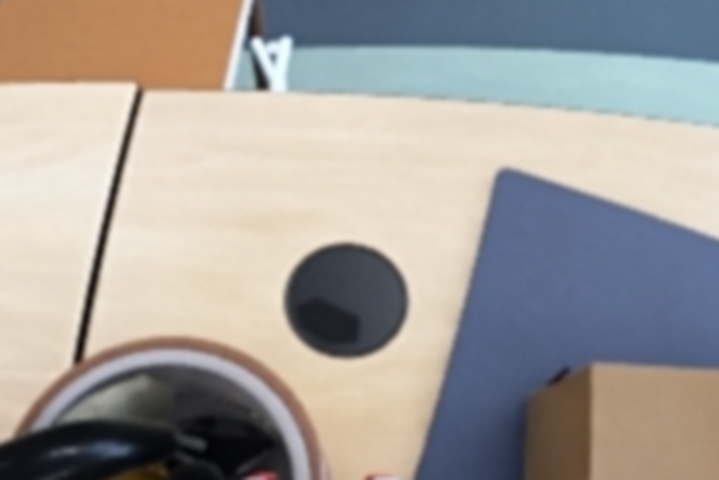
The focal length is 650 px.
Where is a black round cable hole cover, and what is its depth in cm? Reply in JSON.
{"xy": [326, 295], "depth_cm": 28.8}
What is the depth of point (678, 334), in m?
0.270
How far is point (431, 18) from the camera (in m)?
1.382
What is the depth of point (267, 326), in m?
0.283
